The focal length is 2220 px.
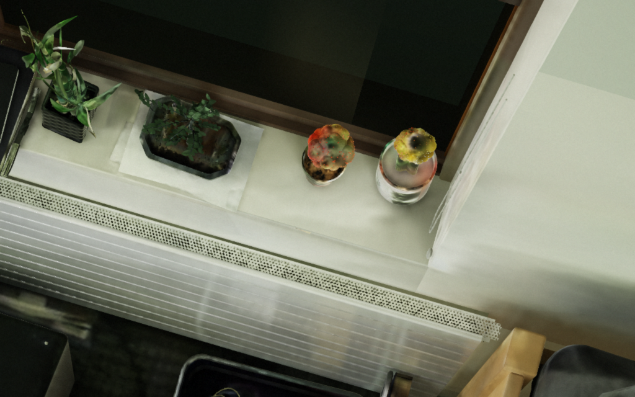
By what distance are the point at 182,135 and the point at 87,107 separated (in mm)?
137

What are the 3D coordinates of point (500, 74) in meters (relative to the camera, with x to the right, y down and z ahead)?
(0.222, -0.150, 2.700)

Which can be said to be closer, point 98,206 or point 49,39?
point 49,39

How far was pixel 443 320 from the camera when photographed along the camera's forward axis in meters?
3.378

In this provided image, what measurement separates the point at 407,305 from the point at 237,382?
0.870 m

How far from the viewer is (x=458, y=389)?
161.23 inches

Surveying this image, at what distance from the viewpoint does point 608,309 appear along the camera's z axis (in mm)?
3147

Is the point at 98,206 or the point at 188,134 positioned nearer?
the point at 188,134

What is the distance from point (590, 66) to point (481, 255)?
902mm

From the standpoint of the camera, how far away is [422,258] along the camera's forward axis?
10.524 feet

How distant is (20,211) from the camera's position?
3401 millimetres

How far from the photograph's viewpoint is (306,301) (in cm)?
344.5

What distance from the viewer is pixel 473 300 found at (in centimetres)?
333.1

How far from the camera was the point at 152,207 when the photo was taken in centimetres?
332.3

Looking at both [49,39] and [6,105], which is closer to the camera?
[49,39]

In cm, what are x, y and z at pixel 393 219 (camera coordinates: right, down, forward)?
(11.0, 3.0, 321.8)

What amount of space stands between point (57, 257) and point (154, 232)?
0.359m
